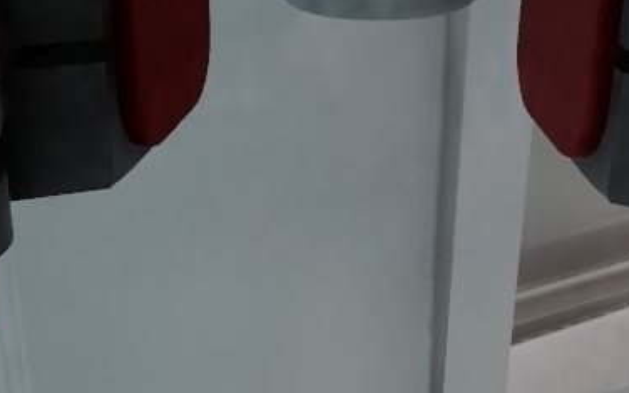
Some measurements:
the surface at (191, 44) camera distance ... 12.9 centimeters
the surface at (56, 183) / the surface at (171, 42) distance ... 2.4 centimeters
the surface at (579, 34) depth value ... 11.0 centimeters
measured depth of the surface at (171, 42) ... 12.1 centimeters
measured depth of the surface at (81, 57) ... 10.8 centimeters
